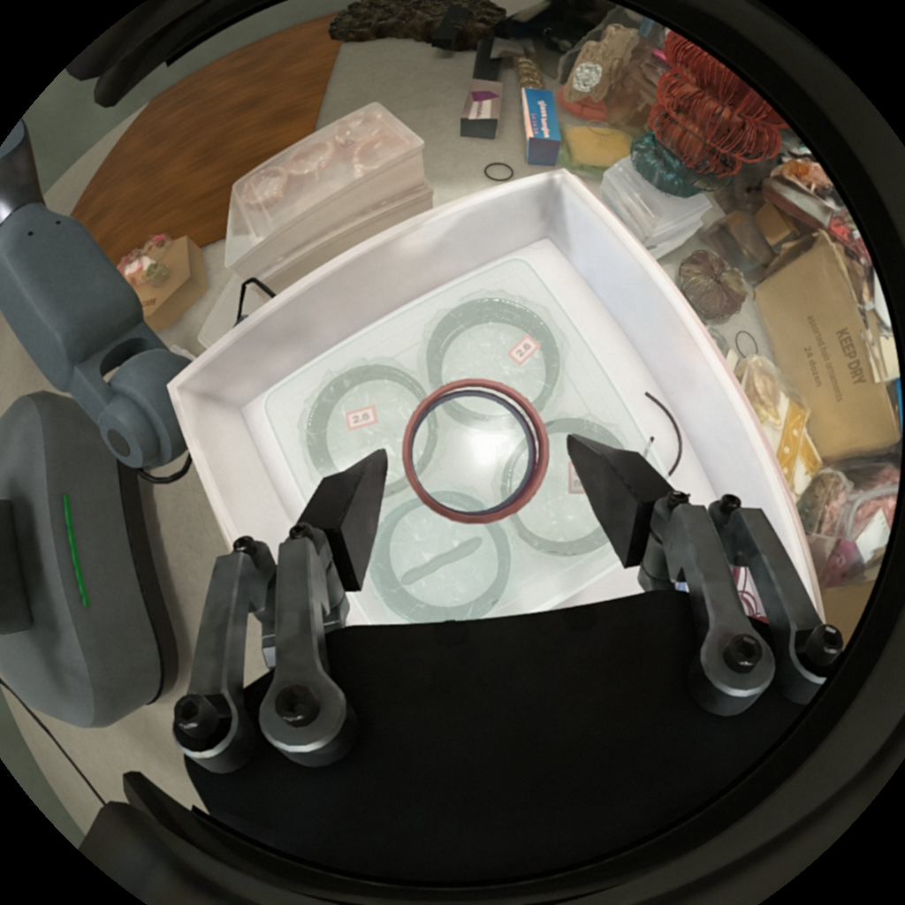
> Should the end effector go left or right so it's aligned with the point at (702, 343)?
Right
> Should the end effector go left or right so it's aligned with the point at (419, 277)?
Left
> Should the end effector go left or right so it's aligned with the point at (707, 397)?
Right
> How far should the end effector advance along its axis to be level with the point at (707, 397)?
Approx. 22mm
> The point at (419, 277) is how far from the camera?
Approx. 182mm
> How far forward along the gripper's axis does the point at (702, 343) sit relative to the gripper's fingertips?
Approx. 22mm
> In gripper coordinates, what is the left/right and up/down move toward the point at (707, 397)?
Right by 116mm, then up by 16mm
